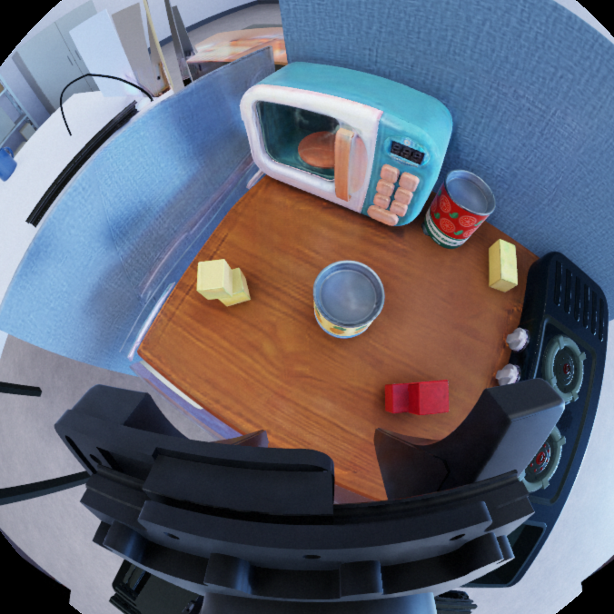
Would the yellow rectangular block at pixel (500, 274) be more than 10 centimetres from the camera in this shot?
Yes
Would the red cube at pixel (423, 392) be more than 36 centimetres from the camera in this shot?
No
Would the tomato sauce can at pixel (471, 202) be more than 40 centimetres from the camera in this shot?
No
